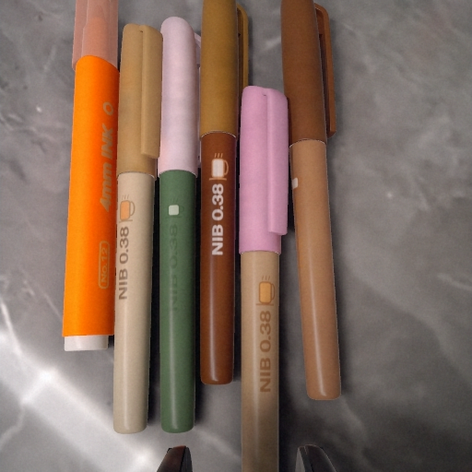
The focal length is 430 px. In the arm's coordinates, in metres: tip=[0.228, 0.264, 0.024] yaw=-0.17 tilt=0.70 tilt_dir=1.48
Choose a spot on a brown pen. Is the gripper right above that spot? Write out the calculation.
Brown pen: pixel (320, 388)
Going straight down, the gripper lands at: (250, 443)
Gap right in the image ≈ 0.020 m
Gap up in the image ≈ 0.015 m
Image right, in the arm's axes = (cos(yaw), sin(yaw)) = (cos(-0.17), sin(-0.17)) = (0.986, -0.169)
Image up, in the arm's axes = (-sin(yaw), cos(yaw)) = (0.169, 0.986)
Move = gap right × image right + gap up × image up = 0.020 × (0.986, -0.169) + 0.015 × (0.169, 0.986) = (0.022, 0.011) m
Goal = tip + move = (0.228, 0.264) + (0.022, 0.011) = (0.250, 0.275) m
Distance to move = √(0.022² + 0.011²) = 0.025 m
Lined up (within 0.02 m)? 0.025 ≥ 0.02, so no
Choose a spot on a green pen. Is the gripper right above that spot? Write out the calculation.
Green pen: pixel (179, 407)
Going straight down, the gripper lands at: (250, 443)
Gap right in the image ≈ -0.021 m
Gap up in the image ≈ 0.010 m
Image right, in the arm's axes = (cos(yaw), sin(yaw)) = (cos(-0.17), sin(-0.17)) = (0.986, -0.169)
Image up, in the arm's axes = (-sin(yaw), cos(yaw)) = (0.169, 0.986)
Move = gap right × image right + gap up × image up = -0.021 × (0.986, -0.169) + 0.010 × (0.169, 0.986) = (-0.019, 0.013) m
Goal = tip + move = (0.228, 0.264) + (-0.019, 0.013) = (0.209, 0.277) m
Distance to move = √((-0.019)² + 0.013²) = 0.023 m
Lined up (within 0.02 m)? 0.023 ≥ 0.02, so no
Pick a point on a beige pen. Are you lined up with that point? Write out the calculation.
Beige pen: pixel (257, 376)
Going straight down, the gripper lands at: (250, 443)
Gap right in the image ≈ 0.002 m
Gap up in the image ≈ 0.019 m
Image right, in the arm's axes = (cos(yaw), sin(yaw)) = (cos(-0.17), sin(-0.17)) = (0.986, -0.169)
Image up, in the arm's axes = (-sin(yaw), cos(yaw)) = (0.169, 0.986)
Move = gap right × image right + gap up × image up = 0.002 × (0.986, -0.169) + 0.019 × (0.169, 0.986) = (0.005, 0.018) m
Goal = tip + move = (0.228, 0.264) + (0.005, 0.018) = (0.233, 0.282) m
Distance to move = √(0.005² + 0.018²) = 0.019 m
Lined up (within 0.02 m)? 0.019 < 0.02, so yes
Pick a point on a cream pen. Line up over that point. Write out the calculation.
Cream pen: pixel (129, 198)
Going straight down, the gripper lands at: (250, 443)
Gap right in the image ≈ -0.039 m
Gap up in the image ≈ 0.071 m
Image right, in the arm's axes = (cos(yaw), sin(yaw)) = (cos(-0.17), sin(-0.17)) = (0.986, -0.169)
Image up, in the arm's axes = (-sin(yaw), cos(yaw)) = (0.169, 0.986)
Move = gap right × image right + gap up × image up = -0.039 × (0.986, -0.169) + 0.071 × (0.169, 0.986) = (-0.026, 0.077) m
Goal = tip + move = (0.228, 0.264) + (-0.026, 0.077) = (0.202, 0.341) m
Distance to move = √((-0.026)² + 0.077²) = 0.081 m
Lined up before moving (within 0.02 m)? 0.081 ≥ 0.02, so no
